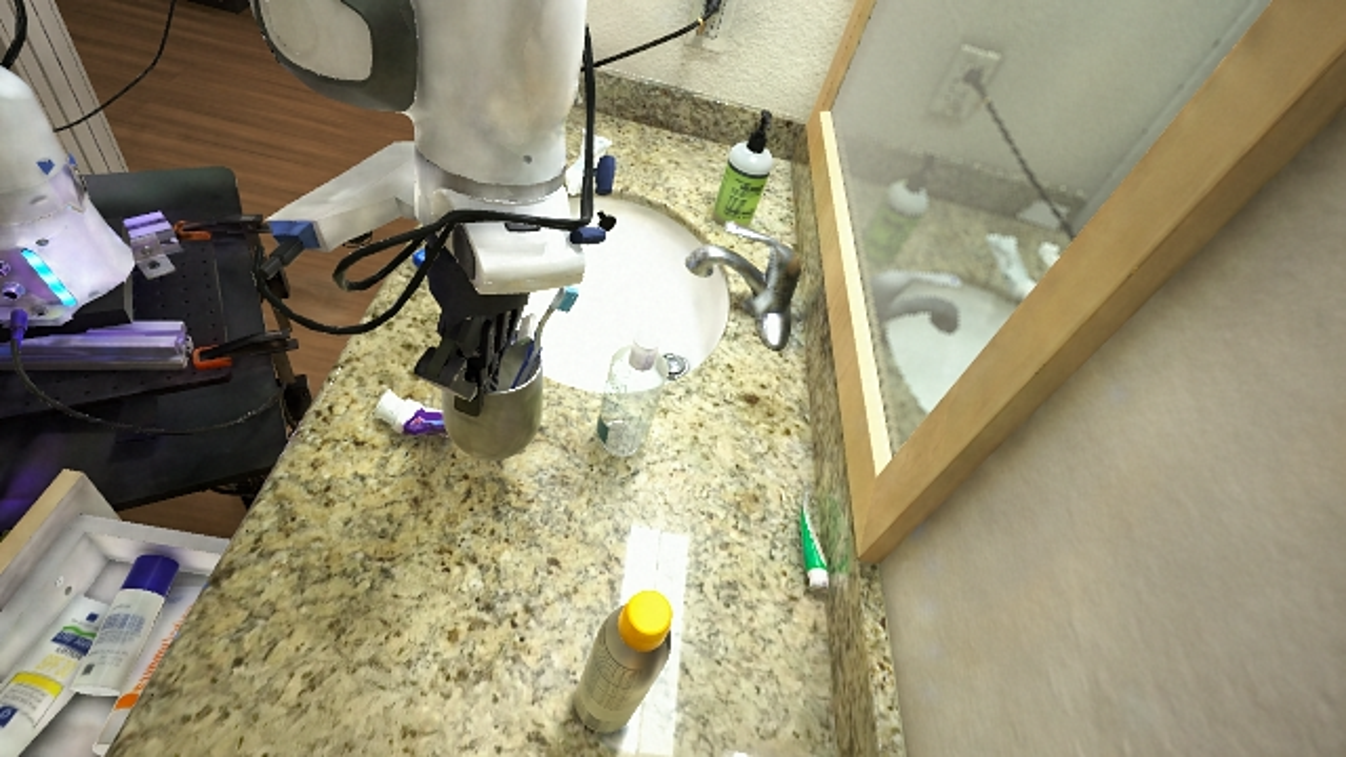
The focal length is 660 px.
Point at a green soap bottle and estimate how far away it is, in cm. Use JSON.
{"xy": [753, 169], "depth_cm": 96.5}
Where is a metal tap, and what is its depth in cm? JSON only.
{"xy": [777, 310], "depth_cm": 90.0}
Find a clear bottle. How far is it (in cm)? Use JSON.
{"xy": [625, 387], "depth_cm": 62.8}
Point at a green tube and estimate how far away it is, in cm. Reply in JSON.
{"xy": [810, 543], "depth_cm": 67.3}
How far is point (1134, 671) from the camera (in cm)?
32.5
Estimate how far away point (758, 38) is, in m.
1.102
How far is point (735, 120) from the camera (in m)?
1.190
